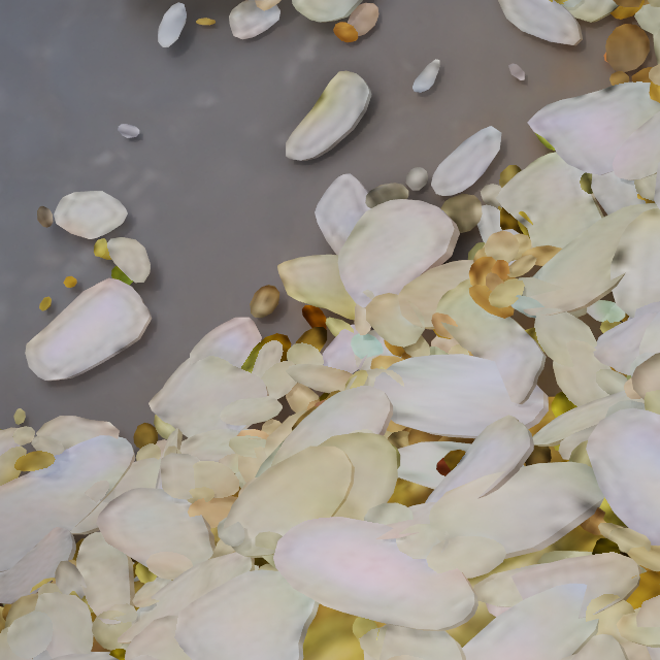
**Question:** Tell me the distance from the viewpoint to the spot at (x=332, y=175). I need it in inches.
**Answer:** It's about 19.0 inches away.

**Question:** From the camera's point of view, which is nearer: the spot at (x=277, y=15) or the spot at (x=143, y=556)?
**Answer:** The spot at (x=143, y=556) is in front.

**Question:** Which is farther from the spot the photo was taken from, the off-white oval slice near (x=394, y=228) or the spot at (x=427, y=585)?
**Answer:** The off-white oval slice near (x=394, y=228) is deeper.

